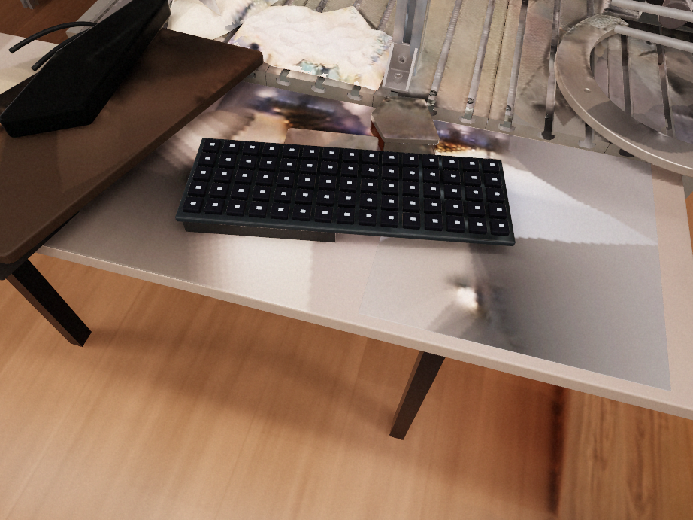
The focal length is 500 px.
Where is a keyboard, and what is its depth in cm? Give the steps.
Position in the image: (289, 204)
Edges: (186, 184), (509, 207)
Apparent span = sqrt((509 - 186)**2 + (207 - 184)**2) = 324 px
Real span ~ 27.9 cm
Depth = focal length * real span / apparent span = 500 * 27.9 / 324 = 43.1 cm
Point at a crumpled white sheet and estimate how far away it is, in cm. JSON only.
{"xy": [351, 54], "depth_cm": 55.3}
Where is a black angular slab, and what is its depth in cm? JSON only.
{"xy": [77, 75], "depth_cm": 47.1}
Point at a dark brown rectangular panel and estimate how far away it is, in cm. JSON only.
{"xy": [10, 199], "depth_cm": 41.3}
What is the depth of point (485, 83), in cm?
53.9
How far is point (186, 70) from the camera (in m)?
0.515
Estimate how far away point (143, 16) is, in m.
0.530
